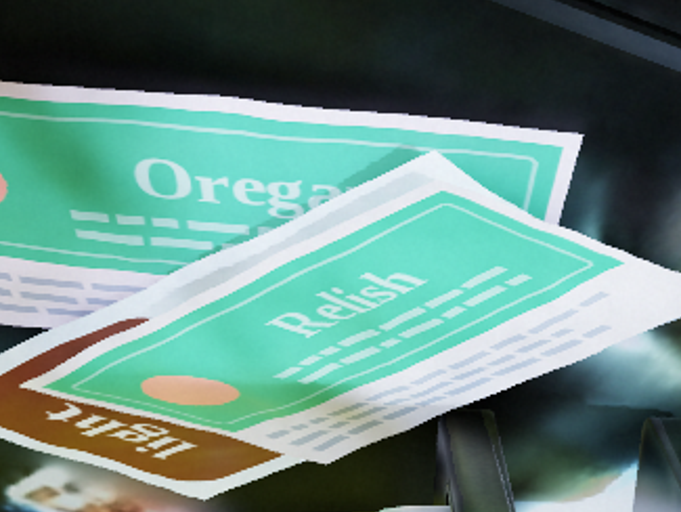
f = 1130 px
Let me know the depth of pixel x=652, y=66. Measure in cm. Depth: 12.4cm.
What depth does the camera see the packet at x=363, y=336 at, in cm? Estimated at 14.4cm.
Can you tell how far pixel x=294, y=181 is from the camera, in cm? About 13.5cm.
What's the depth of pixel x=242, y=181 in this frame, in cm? Around 13.5cm.
